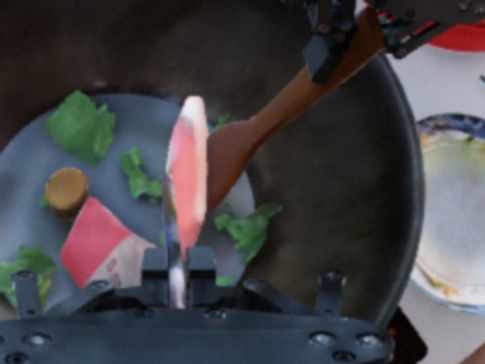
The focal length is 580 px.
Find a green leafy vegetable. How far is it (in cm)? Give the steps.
Pixel: (72, 115)
Opposite edges: (57, 110), (110, 143)
Apparent size = sqrt((110 - 57)**2 + (143 - 110)**2) = 62 px
Physical size ~ 4.9 cm
Distance from the camera = focal length * physical size / apparent size = 580 * 4.9 / 62 = 45.8 cm
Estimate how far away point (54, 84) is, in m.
0.448
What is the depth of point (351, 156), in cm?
35.8
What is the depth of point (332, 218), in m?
0.353
